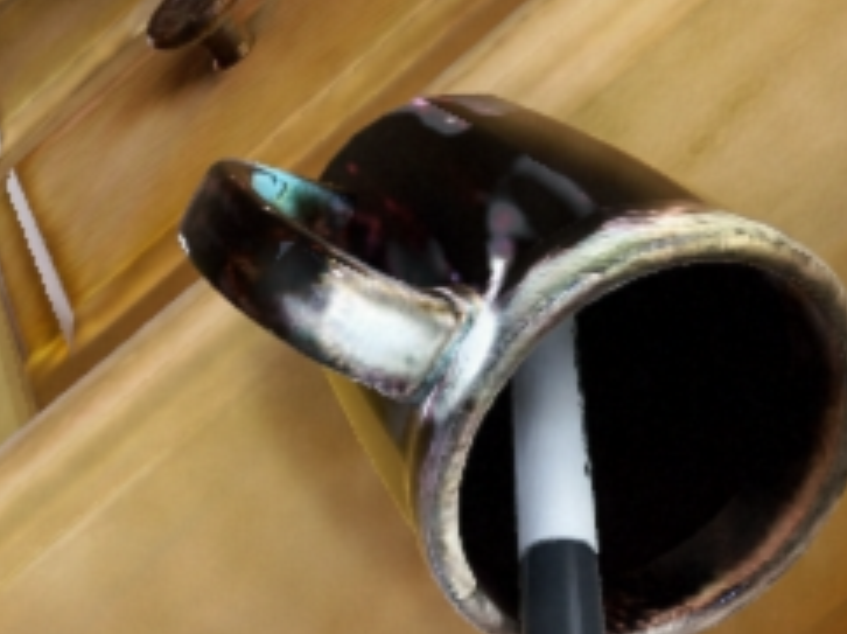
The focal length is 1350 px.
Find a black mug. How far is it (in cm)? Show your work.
Location: (684, 397)
Edge pixels: (392, 109), (762, 594)
Apparent size = sqrt((762 - 392)**2 + (594 - 109)**2) = 610 px
Physical size ~ 10.5 cm
Distance = focal length * physical size / apparent size = 1350 * 10.5 / 610 = 23.2 cm
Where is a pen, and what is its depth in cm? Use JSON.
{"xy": [561, 439], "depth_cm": 21.1}
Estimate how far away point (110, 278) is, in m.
0.316
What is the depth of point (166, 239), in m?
0.313
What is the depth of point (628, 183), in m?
0.199
